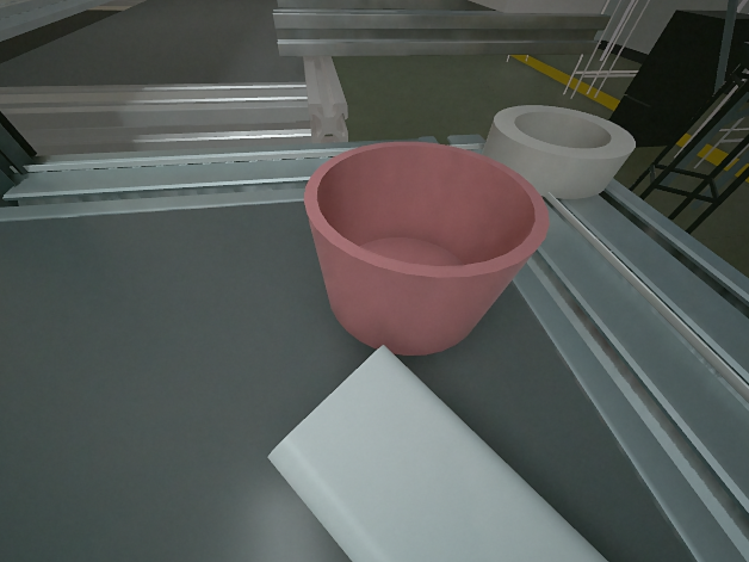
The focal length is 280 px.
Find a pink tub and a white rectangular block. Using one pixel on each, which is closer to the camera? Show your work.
Pink tub: at (414, 226), depth ≈ 10.4 cm
White rectangular block: at (384, 491), depth ≈ 3.0 cm
Compare the depths: 3.0 < 10.4
Closer: white rectangular block
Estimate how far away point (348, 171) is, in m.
0.082
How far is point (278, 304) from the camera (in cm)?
9.2
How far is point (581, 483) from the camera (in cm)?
6.4
